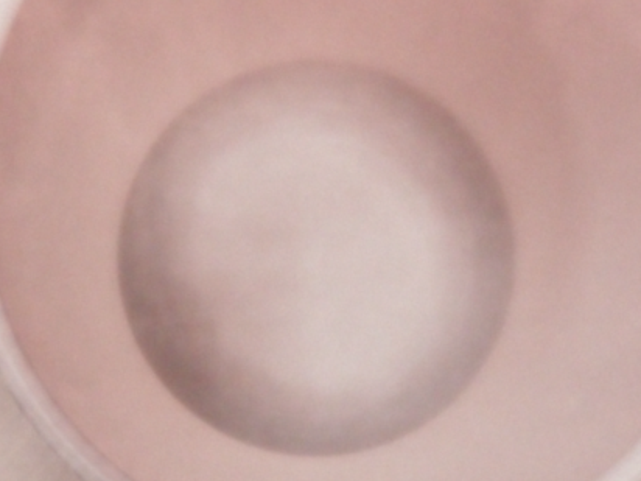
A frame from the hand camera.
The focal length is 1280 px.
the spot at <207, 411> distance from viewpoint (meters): 0.200
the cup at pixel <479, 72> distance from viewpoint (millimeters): 180
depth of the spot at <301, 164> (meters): 0.211
